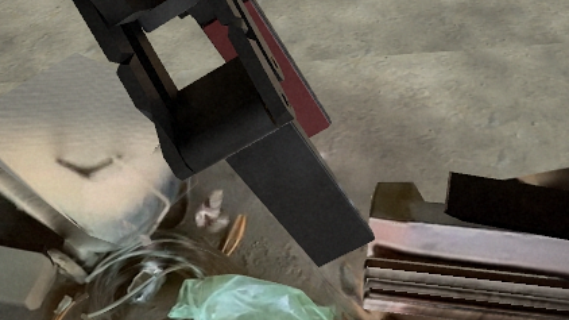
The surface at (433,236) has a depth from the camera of 341 millimeters.
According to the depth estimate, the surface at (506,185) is 365 millimeters from the camera.
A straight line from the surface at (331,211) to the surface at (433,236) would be 157 millimeters long.
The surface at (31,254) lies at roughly 1558 millimeters from the camera.
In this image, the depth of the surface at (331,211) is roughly 201 millimeters.
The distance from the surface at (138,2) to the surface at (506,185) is 275 millimeters.
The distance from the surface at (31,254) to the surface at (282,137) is 1545 millimeters.
